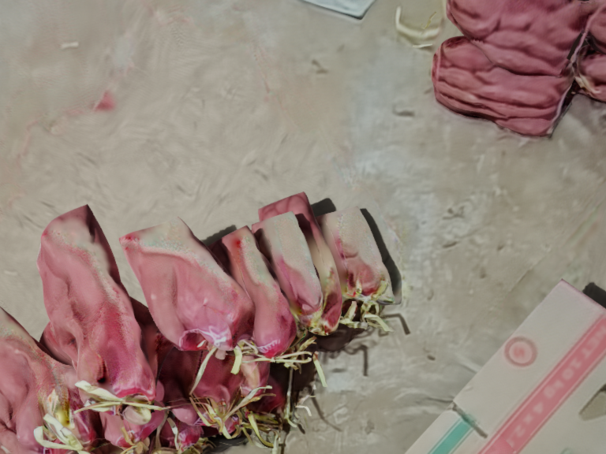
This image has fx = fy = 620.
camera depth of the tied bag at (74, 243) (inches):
43
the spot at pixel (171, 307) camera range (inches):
43
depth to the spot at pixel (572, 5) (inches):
56
